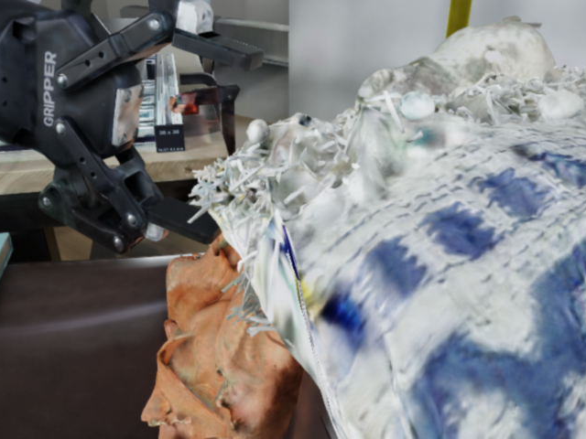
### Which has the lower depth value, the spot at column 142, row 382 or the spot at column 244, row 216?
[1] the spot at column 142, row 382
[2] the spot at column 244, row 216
2

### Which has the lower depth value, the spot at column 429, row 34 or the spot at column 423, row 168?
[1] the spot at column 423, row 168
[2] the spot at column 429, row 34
1

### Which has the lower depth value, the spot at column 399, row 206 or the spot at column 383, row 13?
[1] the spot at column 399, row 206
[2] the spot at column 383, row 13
1

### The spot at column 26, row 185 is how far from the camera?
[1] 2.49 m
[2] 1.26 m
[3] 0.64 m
3

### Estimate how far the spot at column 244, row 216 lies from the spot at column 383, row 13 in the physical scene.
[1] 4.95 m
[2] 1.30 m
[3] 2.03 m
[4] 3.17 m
3

